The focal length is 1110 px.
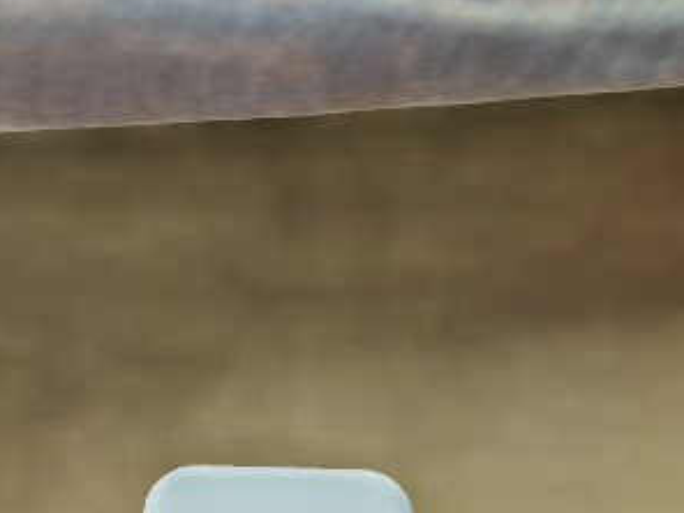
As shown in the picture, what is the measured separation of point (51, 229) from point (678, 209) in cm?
12.2

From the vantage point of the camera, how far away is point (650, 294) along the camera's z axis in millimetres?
213

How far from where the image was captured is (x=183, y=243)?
214 mm

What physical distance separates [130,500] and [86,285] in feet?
0.14

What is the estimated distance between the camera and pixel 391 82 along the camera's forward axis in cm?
19.7

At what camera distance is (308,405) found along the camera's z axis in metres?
0.20

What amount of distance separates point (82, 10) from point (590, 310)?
106 millimetres

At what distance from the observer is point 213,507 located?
0.565 ft

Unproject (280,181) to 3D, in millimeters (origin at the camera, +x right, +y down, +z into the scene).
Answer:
(-12, -15, 221)

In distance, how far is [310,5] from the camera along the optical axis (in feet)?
0.59

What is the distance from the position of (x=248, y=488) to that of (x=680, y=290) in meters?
0.09

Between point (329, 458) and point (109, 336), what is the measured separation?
0.155 feet

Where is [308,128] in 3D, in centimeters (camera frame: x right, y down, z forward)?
(-0.7, -2.6, 22.6)

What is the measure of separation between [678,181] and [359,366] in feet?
0.24

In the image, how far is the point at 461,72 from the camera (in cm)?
19.8

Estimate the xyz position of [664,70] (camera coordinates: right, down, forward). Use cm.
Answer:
(5.7, -3.3, 20.5)

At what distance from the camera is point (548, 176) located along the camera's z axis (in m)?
0.22

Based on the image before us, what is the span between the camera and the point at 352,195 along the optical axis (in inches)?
8.66
